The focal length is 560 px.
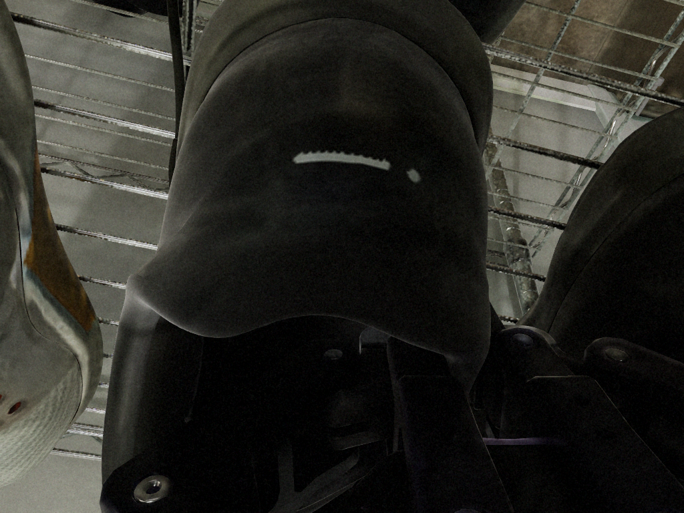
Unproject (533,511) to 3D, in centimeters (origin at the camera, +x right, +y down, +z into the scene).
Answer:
(2.8, 3.7, 8.2)

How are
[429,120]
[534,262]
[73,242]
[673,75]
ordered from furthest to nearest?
[673,75], [534,262], [73,242], [429,120]

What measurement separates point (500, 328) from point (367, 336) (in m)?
0.032

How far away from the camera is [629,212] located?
0.579ft

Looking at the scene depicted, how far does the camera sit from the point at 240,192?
0.102 metres

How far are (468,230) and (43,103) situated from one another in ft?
0.538

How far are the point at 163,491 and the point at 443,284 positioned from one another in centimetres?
5.3

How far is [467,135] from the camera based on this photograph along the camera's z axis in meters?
0.121

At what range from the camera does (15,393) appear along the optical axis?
221mm

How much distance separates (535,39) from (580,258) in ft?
3.194

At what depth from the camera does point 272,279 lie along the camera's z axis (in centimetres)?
8.1

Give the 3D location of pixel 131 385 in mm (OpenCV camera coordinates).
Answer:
(-57, 35, 152)

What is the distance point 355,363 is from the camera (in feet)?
0.385

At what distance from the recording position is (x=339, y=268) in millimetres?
81

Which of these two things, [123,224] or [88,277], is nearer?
[88,277]

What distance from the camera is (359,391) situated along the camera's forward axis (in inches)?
4.62

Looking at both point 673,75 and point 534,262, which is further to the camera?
point 673,75
